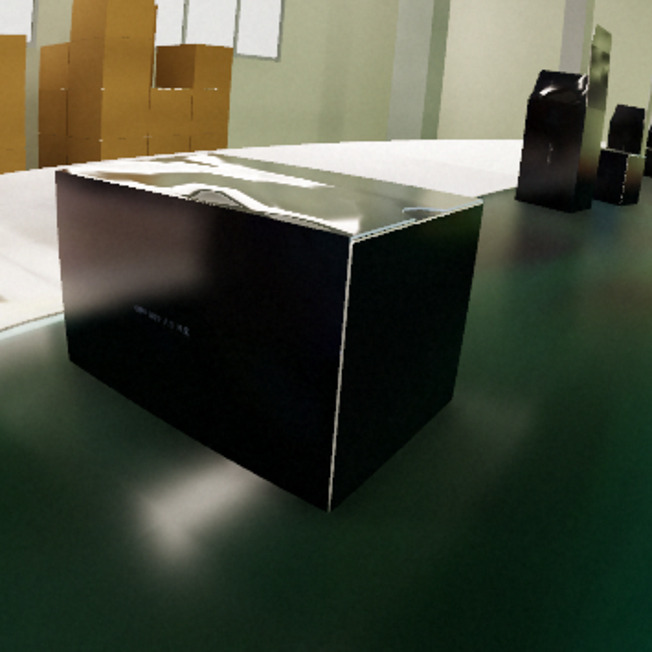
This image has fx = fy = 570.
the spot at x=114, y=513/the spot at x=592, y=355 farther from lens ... spot at x=592, y=355
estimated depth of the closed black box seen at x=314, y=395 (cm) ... 12
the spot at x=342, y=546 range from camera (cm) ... 12
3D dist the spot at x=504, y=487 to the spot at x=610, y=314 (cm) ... 17
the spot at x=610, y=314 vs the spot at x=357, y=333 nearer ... spot at x=357, y=333
